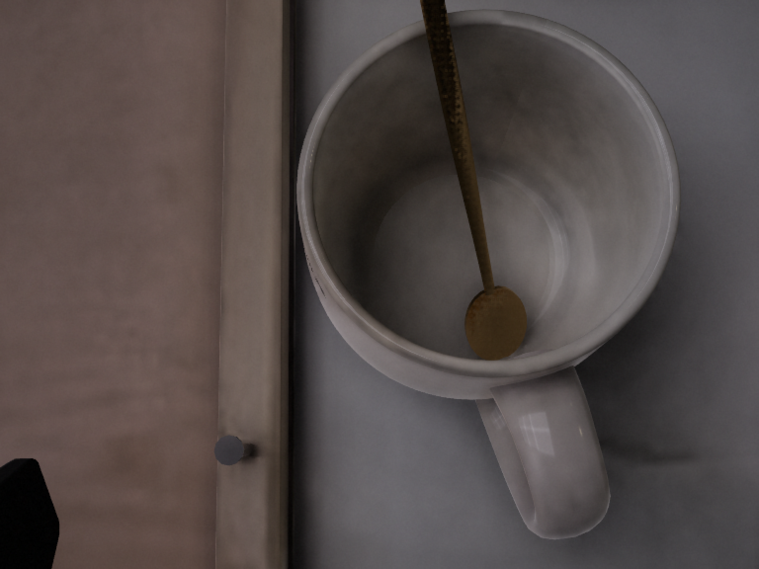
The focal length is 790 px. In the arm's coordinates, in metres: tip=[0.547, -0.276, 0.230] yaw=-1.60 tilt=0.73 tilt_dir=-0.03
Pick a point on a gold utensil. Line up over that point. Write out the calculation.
Gold utensil: at (500, 318)
Spot straight below the gripper: (402, 454)
Error right in the image ≈ 0.030 m
Error up in the image ≈ 0.039 m
Image right, in the arm's axes = (cos(yaw), sin(yaw)) = (cos(-1.60), sin(-1.60)) = (-0.029, -1.000)
Image up, in the arm's axes = (-sin(yaw), cos(yaw)) = (1.000, -0.029)
Move = error right · image right + error up · image up = 0.030 · (-0.029, -1.000) + 0.039 · (1.000, -0.029) = (0.038, -0.031) m
New position = tip + move = (0.547, -0.276) + (0.038, -0.031) = (0.585, -0.307) m
Length of the move = √(0.038² + (-0.031)²) = 0.049 m
Already lined up (within 0.02 m)? 0.049 ≥ 0.02, so no
